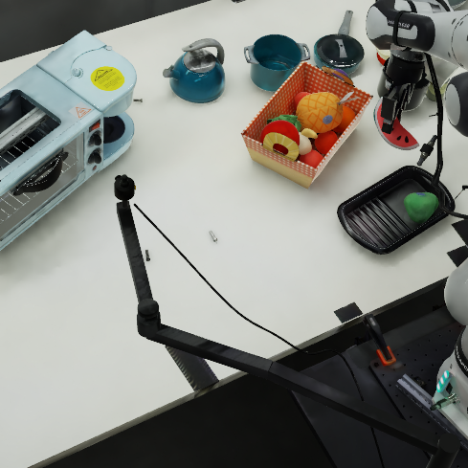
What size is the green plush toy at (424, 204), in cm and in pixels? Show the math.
Real size ≈ 7.1 cm
Edges: (407, 212), (437, 198)
Size in the image = √((437 - 407)² + (212 - 198)²) = 33 px
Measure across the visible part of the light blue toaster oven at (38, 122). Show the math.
Real size ≈ 24.7 cm
Edges: (7, 83), (85, 181)
Size in the image = √((85 - 7)² + (181 - 83)²) = 125 px
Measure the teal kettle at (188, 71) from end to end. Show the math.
Real size ≈ 13.8 cm
Edges: (162, 72), (223, 70)
Size in the image = √((223 - 162)² + (72 - 70)²) = 61 px
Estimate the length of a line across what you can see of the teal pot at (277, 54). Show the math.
Real size ≈ 12.9 cm
Edges: (250, 78), (291, 38)
Size in the image = √((291 - 250)² + (78 - 38)²) = 57 px
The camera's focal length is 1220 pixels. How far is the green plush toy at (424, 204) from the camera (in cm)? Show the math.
Depth = focal length × real size / size in the image = 1220 × 7.1 / 33 = 262.5 cm
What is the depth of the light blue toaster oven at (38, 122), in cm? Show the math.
Depth = focal length × real size / size in the image = 1220 × 24.7 / 125 = 241.1 cm
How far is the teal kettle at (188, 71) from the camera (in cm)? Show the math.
Depth = focal length × real size / size in the image = 1220 × 13.8 / 61 = 276.0 cm
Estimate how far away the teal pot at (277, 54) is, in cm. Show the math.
Depth = focal length × real size / size in the image = 1220 × 12.9 / 57 = 276.1 cm
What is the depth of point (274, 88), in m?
2.734
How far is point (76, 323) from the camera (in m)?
2.298
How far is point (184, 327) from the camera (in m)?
2.330
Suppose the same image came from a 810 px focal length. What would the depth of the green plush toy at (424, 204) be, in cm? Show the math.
Depth = focal length × real size / size in the image = 810 × 7.1 / 33 = 174.3 cm
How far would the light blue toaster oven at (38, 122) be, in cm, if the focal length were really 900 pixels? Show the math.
Depth = focal length × real size / size in the image = 900 × 24.7 / 125 = 177.8 cm
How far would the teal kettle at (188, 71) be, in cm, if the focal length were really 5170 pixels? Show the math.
Depth = focal length × real size / size in the image = 5170 × 13.8 / 61 = 1169.6 cm
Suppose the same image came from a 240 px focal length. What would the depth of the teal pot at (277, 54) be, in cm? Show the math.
Depth = focal length × real size / size in the image = 240 × 12.9 / 57 = 54.3 cm
